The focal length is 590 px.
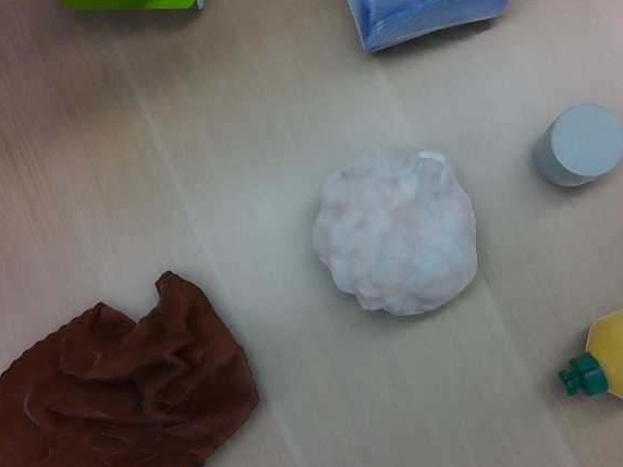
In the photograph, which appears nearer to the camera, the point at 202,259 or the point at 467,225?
the point at 467,225

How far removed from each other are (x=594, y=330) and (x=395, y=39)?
0.850 feet

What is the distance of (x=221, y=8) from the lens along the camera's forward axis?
487 mm

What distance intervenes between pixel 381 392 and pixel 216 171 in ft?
0.71

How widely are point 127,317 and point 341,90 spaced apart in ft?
0.80

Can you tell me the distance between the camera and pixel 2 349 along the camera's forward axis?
0.47m

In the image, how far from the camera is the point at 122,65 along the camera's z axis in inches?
19.30

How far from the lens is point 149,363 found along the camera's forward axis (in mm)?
431

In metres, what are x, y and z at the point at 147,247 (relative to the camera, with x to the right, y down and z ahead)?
(-0.129, 0.011, 0.473)

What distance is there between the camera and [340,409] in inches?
17.51

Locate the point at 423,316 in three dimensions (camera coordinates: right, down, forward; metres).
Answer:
(0.086, 0.064, 0.446)

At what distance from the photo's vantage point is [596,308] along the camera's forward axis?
433 mm

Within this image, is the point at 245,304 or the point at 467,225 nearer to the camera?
the point at 467,225

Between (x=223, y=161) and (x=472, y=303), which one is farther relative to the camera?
(x=223, y=161)

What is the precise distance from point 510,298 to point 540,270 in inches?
1.28

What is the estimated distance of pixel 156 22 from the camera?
49.1 centimetres

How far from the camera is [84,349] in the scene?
451mm
